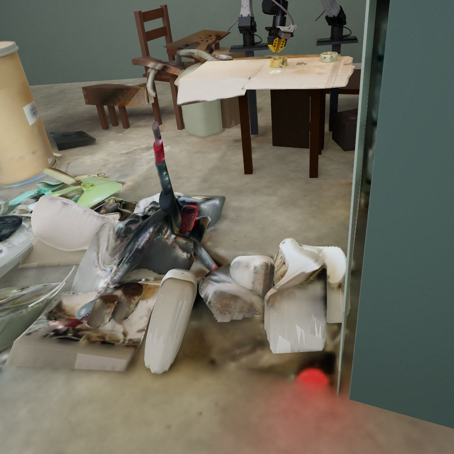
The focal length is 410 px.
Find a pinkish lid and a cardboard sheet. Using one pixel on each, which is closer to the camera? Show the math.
Pinkish lid: at (56, 218), depth ~ 139.9 cm
Cardboard sheet: at (253, 74), depth ~ 179.5 cm
Comparison: 139.9 < 179.5
Answer: pinkish lid
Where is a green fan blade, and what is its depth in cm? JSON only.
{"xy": [93, 193], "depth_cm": 187.1}
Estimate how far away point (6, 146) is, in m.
2.117
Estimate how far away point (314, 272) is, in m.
1.180
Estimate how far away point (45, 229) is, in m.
1.412
